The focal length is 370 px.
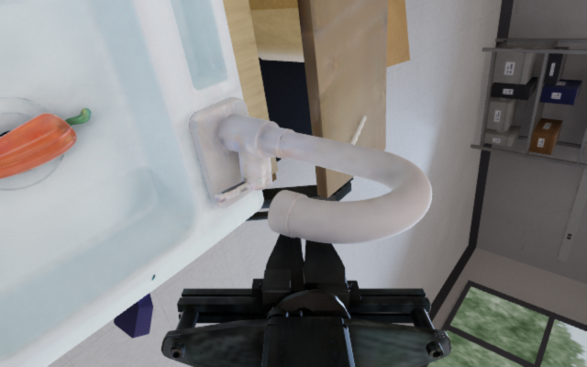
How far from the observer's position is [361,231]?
158 mm

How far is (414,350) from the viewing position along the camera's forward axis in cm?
13.2

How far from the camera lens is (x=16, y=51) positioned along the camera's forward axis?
237mm

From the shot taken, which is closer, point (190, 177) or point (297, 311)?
point (297, 311)

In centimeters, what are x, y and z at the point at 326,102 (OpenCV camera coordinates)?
(3.7, -8.9, 41.1)

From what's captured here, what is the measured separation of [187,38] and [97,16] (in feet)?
0.214

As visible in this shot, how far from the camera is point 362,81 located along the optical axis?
457 mm

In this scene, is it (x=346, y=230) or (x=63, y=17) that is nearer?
(x=346, y=230)

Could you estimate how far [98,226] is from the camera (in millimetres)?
305

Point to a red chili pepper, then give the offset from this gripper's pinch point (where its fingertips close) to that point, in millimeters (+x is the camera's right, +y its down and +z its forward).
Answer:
(52, 130), offset (-158, -68, 48)

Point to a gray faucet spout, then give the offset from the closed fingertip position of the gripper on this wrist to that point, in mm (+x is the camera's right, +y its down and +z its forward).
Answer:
[412,188], offset (51, -32, -18)

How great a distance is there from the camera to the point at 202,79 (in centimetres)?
30.4

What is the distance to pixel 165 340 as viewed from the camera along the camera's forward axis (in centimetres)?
13.1

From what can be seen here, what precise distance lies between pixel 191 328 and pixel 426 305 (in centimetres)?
8.9

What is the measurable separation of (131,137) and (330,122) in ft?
0.701

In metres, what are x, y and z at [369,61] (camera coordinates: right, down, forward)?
(0.092, -0.148, 0.457)

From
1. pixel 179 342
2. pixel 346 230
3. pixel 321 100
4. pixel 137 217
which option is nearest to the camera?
pixel 179 342

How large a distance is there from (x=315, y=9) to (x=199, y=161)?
0.189 m

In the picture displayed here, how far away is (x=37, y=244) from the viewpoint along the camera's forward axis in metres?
0.273
